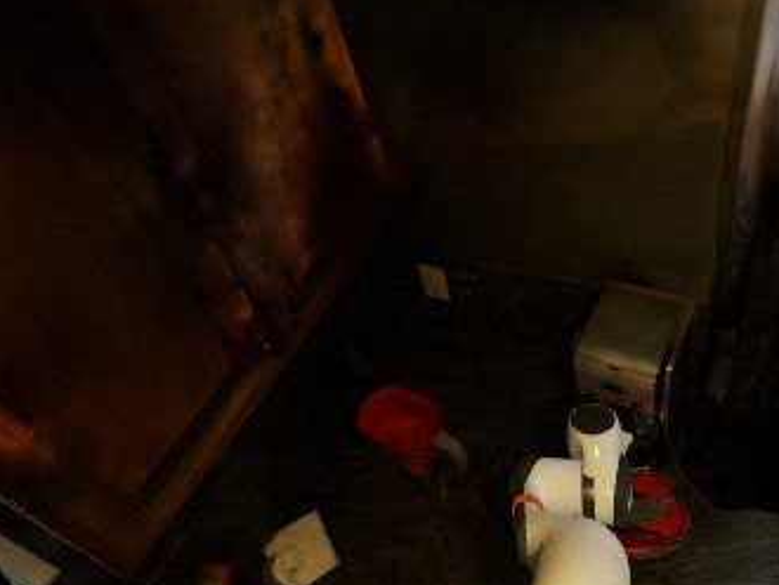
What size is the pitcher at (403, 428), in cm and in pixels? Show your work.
True size ~ 28.4 cm
Edges: (380, 387), (442, 494)
Apparent size = sqrt((442 - 380)**2 + (494 - 387)**2) = 124 px
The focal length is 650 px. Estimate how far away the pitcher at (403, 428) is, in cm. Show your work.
Depth = focal length * true size / apparent size = 650 * 28.4 / 124 = 148.9 cm
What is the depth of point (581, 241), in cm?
134.3
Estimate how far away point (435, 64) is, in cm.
119.2
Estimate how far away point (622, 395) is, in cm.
124.4
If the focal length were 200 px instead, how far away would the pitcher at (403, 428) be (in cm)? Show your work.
Depth = focal length * true size / apparent size = 200 * 28.4 / 124 = 45.8 cm
